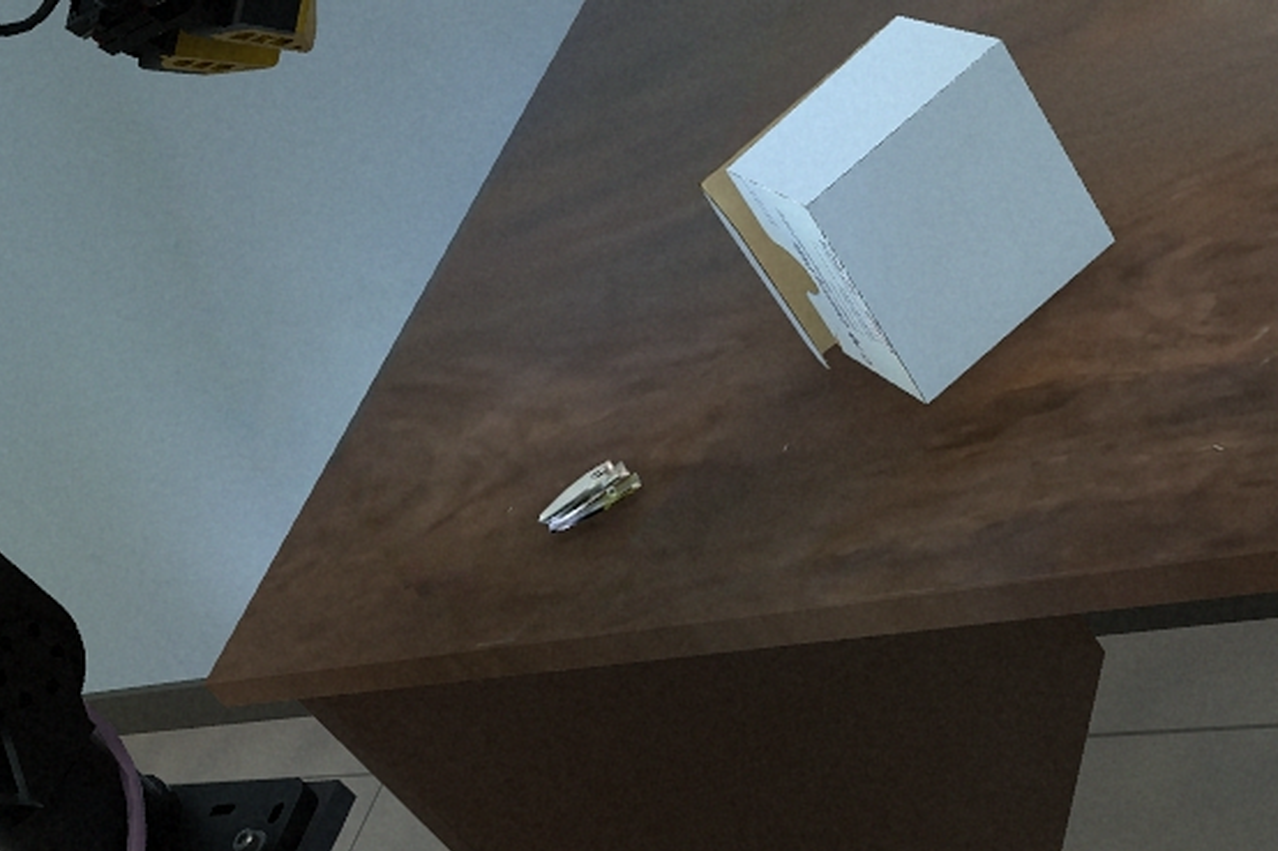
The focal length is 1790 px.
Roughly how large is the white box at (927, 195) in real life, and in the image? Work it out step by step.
Real size ≈ 13.2 cm
Endpoints: (786, 315), (1037, 103)
Size in the image = √((1037 − 786)² + (315 − 103)²) = 329 px
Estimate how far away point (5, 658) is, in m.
0.69
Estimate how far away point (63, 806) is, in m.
0.72
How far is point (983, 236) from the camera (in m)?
0.65
